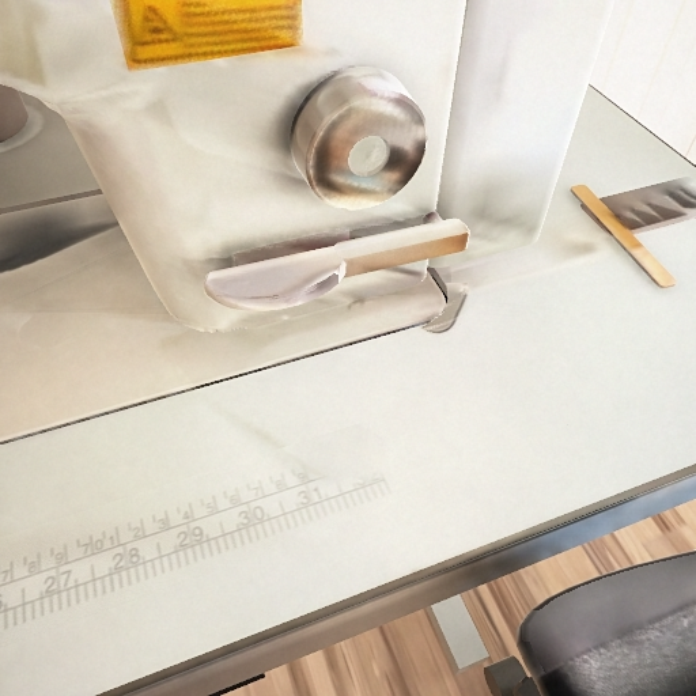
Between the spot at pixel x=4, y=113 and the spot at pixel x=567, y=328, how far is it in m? 0.398
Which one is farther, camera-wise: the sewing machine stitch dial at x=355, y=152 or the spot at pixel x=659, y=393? spot at pixel x=659, y=393
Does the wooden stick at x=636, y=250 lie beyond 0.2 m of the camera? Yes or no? yes
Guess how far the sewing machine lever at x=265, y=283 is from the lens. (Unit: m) 0.264
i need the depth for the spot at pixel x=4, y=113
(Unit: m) 0.417
